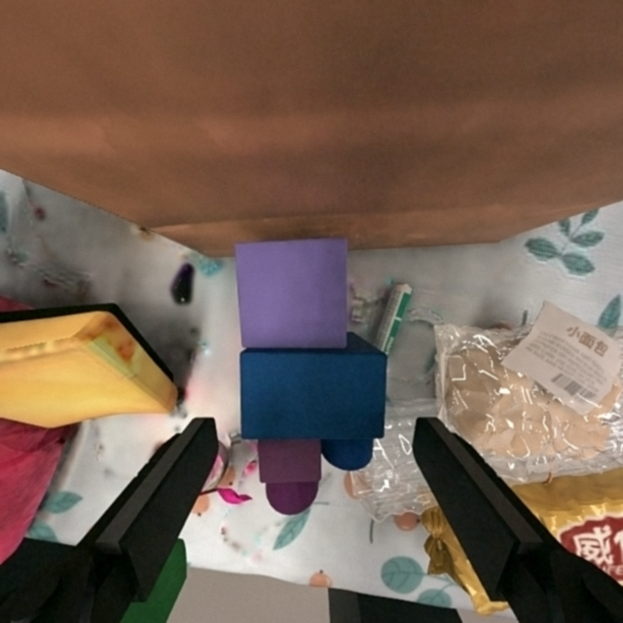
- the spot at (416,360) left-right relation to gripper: right
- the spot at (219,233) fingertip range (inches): 4.2
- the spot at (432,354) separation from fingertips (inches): 4.4
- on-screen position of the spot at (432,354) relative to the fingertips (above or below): above
